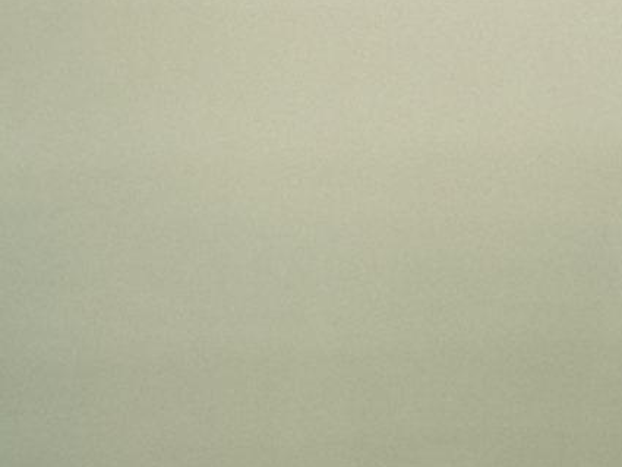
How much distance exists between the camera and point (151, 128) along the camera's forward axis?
0.02 m

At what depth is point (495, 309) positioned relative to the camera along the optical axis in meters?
0.02

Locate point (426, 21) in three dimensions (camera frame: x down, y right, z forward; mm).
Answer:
(-3, 2, 20)

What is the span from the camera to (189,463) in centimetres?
2.4

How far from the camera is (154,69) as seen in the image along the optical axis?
0.066 ft

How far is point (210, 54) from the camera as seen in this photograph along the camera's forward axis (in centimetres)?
2.0

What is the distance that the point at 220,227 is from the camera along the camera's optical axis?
22 mm

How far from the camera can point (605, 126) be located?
22 mm

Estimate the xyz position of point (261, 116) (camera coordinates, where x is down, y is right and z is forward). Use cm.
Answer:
(-0.2, -0.1, 2.1)

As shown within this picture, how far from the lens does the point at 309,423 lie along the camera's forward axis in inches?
0.93

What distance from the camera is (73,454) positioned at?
2.3cm

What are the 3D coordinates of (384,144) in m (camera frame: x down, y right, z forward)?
(-0.001, 0.001, 0.021)
